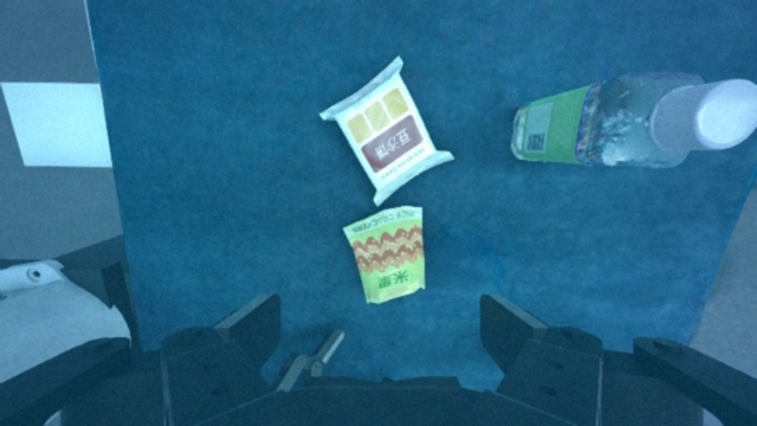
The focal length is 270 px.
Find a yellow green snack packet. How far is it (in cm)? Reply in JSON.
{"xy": [371, 243], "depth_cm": 29.4}
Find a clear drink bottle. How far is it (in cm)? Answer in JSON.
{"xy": [557, 126], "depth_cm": 21.2}
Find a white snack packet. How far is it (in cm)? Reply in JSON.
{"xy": [394, 144], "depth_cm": 26.4}
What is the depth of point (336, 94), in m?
0.280
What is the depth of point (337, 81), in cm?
27.7
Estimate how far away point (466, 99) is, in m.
0.281
